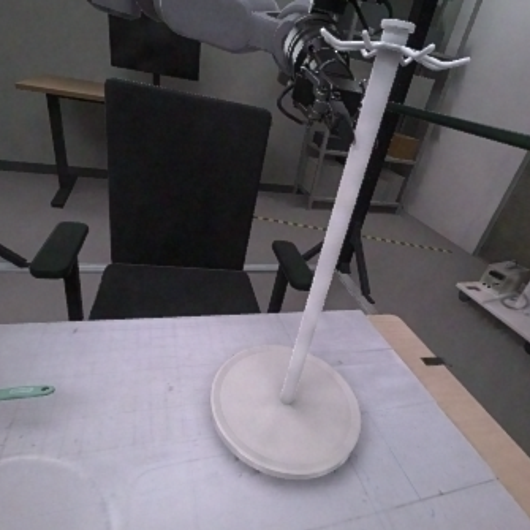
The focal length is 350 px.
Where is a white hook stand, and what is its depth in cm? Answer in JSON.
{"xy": [306, 429], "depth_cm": 44.4}
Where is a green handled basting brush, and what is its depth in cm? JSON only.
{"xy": [29, 389], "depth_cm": 39.8}
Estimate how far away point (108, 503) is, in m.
0.36
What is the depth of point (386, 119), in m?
1.76
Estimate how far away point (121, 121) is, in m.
0.92
